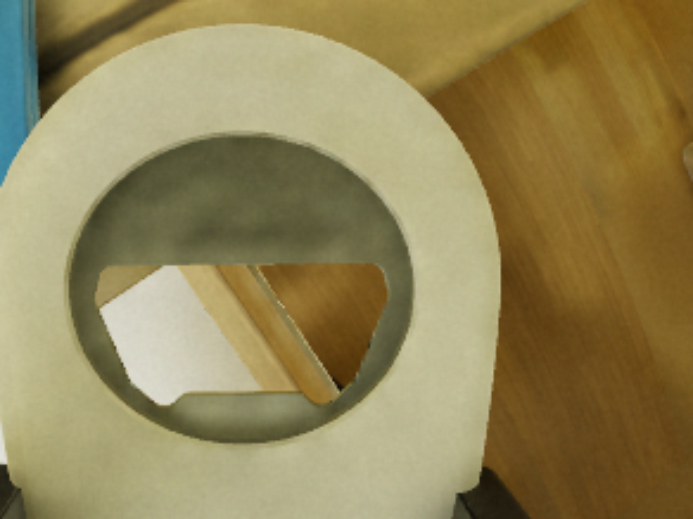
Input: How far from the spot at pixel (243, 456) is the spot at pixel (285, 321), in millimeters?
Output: Looks like 252 mm.
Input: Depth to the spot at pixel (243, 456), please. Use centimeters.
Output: The camera is 5.3 cm from the spot at pixel (243, 456).
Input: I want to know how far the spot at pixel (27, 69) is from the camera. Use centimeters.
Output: About 8.7 cm.
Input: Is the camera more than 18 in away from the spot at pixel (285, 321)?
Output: Nope.
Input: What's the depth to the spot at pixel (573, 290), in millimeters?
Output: It's about 1116 mm away.
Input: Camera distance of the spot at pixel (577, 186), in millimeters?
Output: It's roughly 1087 mm from the lens.
